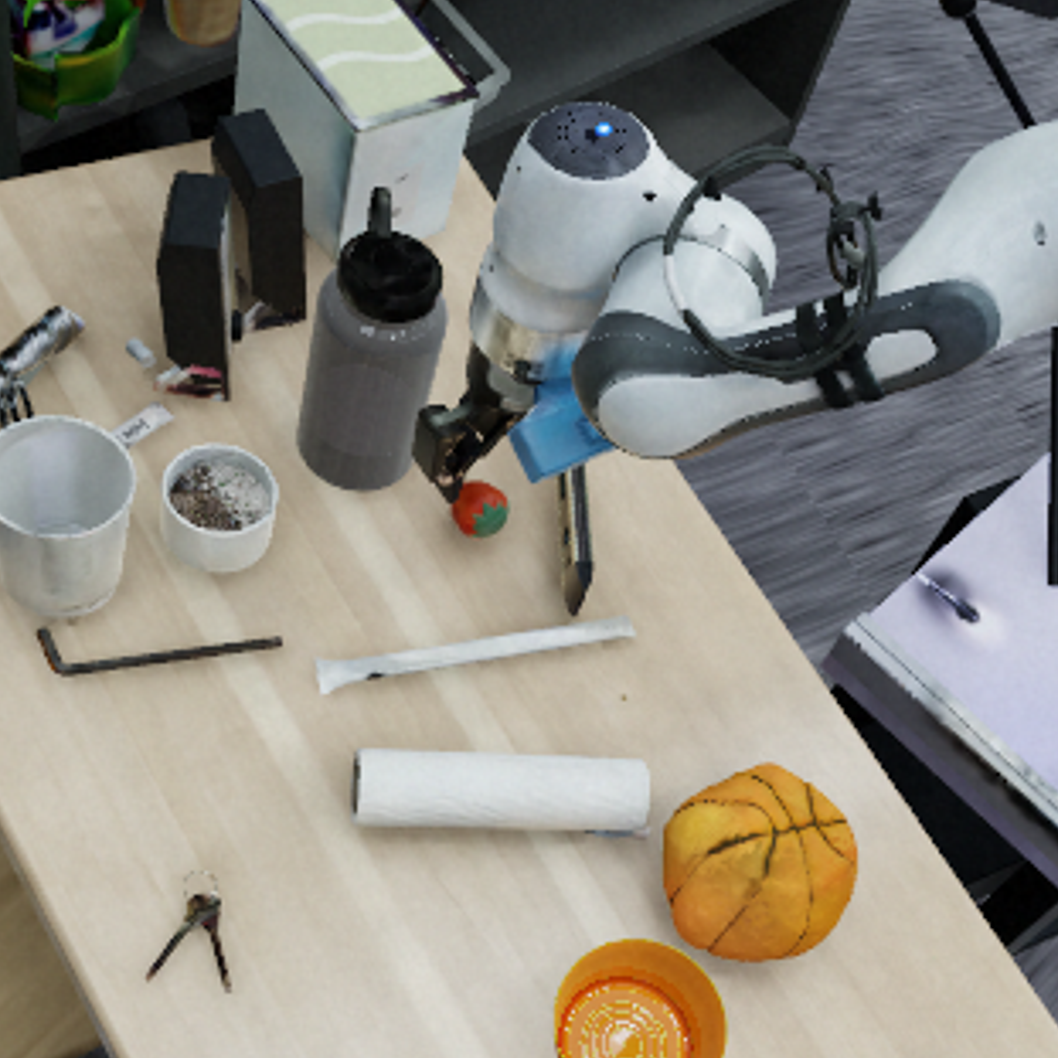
How wide is the orange ball at (777, 845)? 0.14 meters
